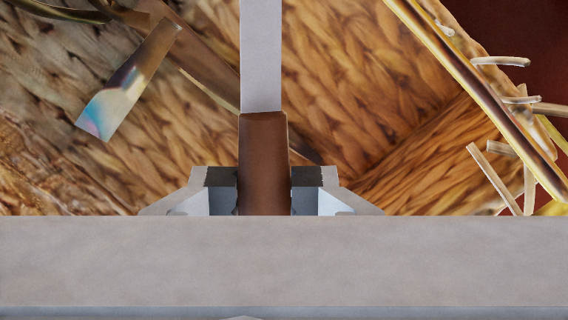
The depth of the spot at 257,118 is 202 mm.
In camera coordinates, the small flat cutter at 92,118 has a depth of 447 mm.
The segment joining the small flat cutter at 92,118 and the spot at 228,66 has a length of 100 mm.
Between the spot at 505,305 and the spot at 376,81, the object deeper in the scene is the spot at 376,81.
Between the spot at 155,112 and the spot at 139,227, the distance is 297 mm.
